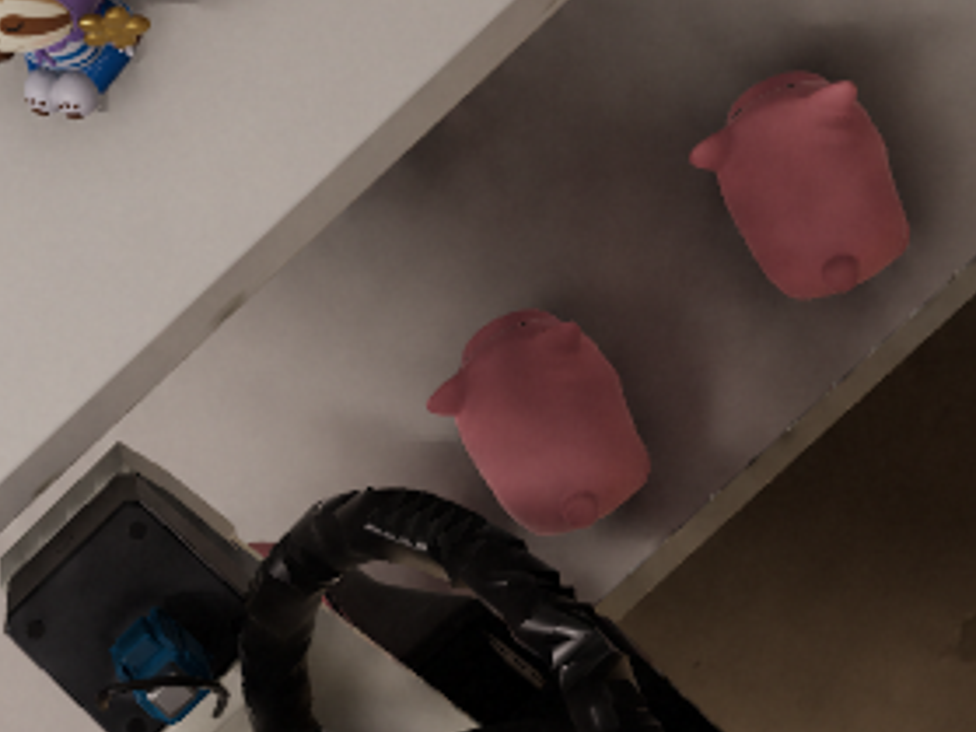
**Find the true width of the pink plastic toy at (512, 429). In mm, please.**
approximately 33 mm

**Guess how far the pink plastic toy at (512, 429) is from the lens. In mm, please.**
approximately 781 mm

